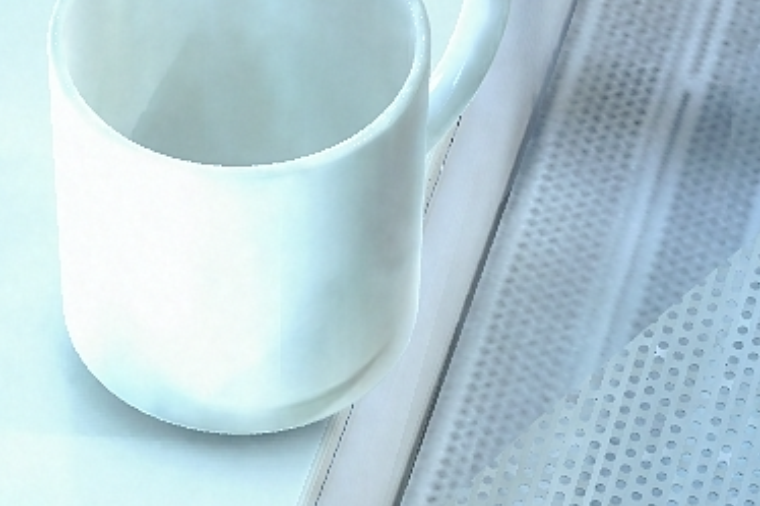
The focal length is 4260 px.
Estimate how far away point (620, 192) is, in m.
1.349
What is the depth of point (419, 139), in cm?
102.0
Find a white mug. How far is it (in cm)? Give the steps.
Position in the image: (234, 257)
Edges: (53, 141), (424, 194)
Apparent size = √((424 - 53)² + (194 - 141)²) = 375 px
Actual size ≈ 9.1 cm
Depth = focal length × actual size / apparent size = 4260 × 9.1 / 375 = 103.4 cm
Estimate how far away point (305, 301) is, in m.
1.022
